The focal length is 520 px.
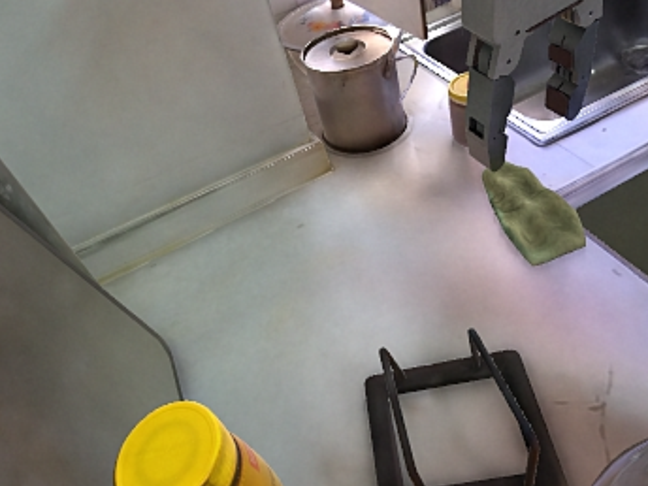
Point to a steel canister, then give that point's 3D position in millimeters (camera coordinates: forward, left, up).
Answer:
(368,87), at (676, -62, 214)

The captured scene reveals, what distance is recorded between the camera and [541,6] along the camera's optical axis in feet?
1.347

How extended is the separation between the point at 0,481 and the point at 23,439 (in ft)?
0.102

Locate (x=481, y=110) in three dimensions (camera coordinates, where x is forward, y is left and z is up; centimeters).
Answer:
(48.6, -15.6, 13.3)

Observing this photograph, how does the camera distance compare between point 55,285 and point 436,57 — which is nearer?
point 55,285

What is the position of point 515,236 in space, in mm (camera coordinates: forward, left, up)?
(569, -214, 12)

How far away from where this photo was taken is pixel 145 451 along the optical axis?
0.914 feet

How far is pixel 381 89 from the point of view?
687mm

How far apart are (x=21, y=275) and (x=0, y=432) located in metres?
0.133

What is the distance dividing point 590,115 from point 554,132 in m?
0.061

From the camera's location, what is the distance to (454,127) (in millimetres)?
693

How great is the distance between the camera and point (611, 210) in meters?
0.731

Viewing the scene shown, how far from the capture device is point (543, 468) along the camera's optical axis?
0.421 meters

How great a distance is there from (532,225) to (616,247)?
32.9cm

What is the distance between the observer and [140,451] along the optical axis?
10.99 inches

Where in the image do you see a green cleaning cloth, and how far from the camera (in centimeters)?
(524,200), 60.0 centimeters

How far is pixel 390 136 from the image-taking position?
0.747 metres
